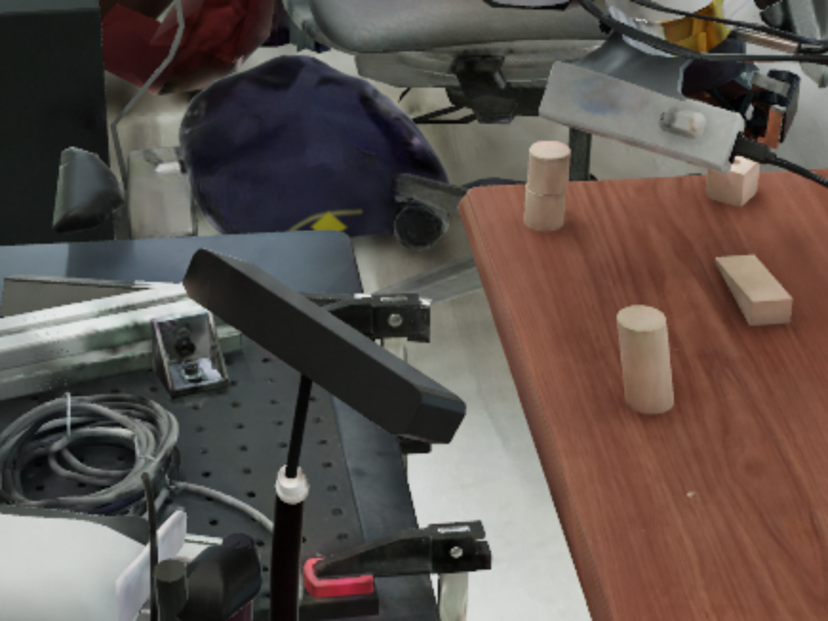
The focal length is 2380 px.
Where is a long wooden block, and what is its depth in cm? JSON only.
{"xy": [773, 303], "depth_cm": 161.5}
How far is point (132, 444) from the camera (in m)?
1.487
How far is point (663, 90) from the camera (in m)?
1.528
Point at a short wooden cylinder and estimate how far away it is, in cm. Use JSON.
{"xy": [539, 208], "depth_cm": 170.7}
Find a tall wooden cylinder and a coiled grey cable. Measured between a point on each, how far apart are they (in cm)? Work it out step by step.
Tall wooden cylinder: pixel (648, 351), depth ≈ 150.2 cm
Coiled grey cable: pixel (4, 484), depth ≈ 143.8 cm
Offset across the image ≈ 39.8 cm
Depth offset = 150.2 - 143.8 = 6.4 cm
Straight-line distance = sqrt(offset across the image^2 + depth offset^2) = sqrt(39.8^2 + 6.4^2) = 40.3 cm
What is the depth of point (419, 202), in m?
3.166
